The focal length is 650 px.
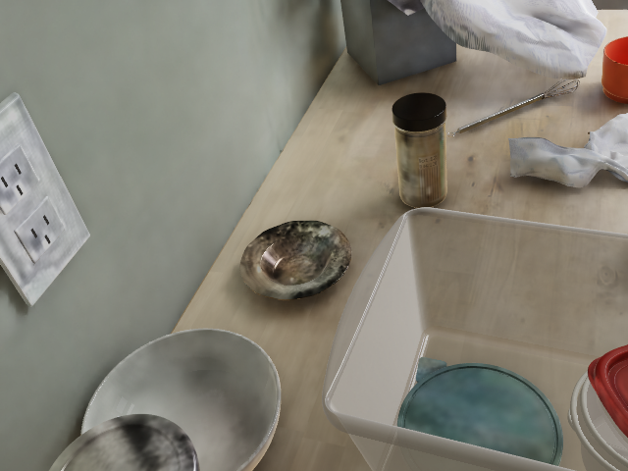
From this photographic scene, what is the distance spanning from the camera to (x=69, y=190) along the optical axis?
443 mm

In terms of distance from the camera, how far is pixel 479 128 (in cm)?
74.4

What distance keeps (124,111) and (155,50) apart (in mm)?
64

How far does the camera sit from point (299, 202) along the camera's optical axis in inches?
27.23

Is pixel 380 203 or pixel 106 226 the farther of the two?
pixel 380 203

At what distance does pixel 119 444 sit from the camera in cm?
27.0

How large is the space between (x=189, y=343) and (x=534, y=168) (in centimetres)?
37.5

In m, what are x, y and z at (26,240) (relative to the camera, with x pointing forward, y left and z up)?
(0.399, 0.176, -0.003)

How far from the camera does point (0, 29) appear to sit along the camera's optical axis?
37.5cm

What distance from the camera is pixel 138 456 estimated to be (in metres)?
0.264

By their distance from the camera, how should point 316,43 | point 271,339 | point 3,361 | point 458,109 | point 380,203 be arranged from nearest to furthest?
1. point 3,361
2. point 271,339
3. point 380,203
4. point 458,109
5. point 316,43

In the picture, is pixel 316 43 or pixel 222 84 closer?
pixel 222 84

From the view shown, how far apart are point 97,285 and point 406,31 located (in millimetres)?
521

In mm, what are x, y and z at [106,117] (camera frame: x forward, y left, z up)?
(471, 150, 86)

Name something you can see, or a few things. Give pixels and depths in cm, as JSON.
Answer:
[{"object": "white napkin", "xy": [527, 158], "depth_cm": 64.7}, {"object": "glass jar", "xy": [412, 149], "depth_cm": 60.6}, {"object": "small metal dish", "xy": [278, 252], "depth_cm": 62.5}, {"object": "small metal whisk", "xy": [527, 101], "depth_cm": 75.0}]

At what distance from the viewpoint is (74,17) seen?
1.411 ft

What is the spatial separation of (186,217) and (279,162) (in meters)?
0.191

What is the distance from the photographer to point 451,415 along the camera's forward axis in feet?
1.526
